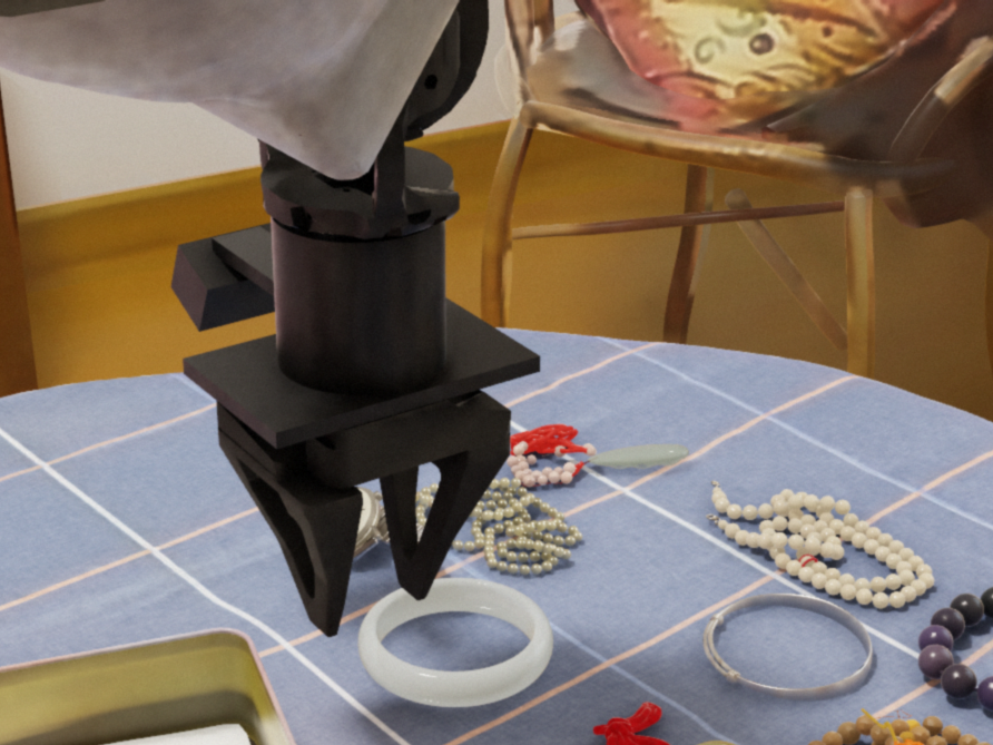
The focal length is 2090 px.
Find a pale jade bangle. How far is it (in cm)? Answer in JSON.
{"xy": [511, 603], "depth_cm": 83.0}
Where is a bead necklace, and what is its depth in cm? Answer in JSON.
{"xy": [550, 548], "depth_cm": 87.1}
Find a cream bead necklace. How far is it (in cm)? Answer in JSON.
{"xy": [772, 543], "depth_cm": 87.4}
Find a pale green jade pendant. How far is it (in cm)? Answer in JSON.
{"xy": [674, 454], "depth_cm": 93.9}
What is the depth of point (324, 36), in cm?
42.8
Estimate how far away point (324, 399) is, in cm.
67.9
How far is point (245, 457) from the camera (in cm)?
70.7
